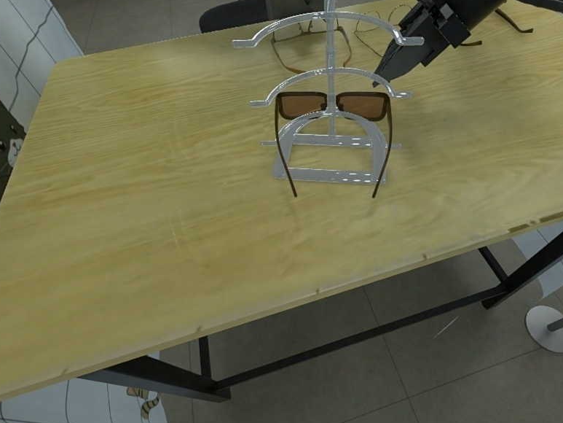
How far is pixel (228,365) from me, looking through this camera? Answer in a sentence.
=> The depth of pixel (228,365) is 97.8 centimeters.
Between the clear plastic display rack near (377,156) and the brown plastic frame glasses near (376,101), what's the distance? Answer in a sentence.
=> The actual distance between the clear plastic display rack near (377,156) and the brown plastic frame glasses near (376,101) is close to 7.0 centimeters.
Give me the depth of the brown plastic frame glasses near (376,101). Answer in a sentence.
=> From the look of it, the brown plastic frame glasses near (376,101) are 37.9 centimeters from the camera.
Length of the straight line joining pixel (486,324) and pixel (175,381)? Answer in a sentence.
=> A straight line from pixel (486,324) to pixel (175,381) would be 90.8 centimeters long.
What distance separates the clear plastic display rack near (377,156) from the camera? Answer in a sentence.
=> The camera is separated from the clear plastic display rack near (377,156) by 39.0 centimeters.
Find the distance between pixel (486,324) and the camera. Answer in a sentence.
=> From the viewpoint of this photo, pixel (486,324) is 91.5 centimeters away.
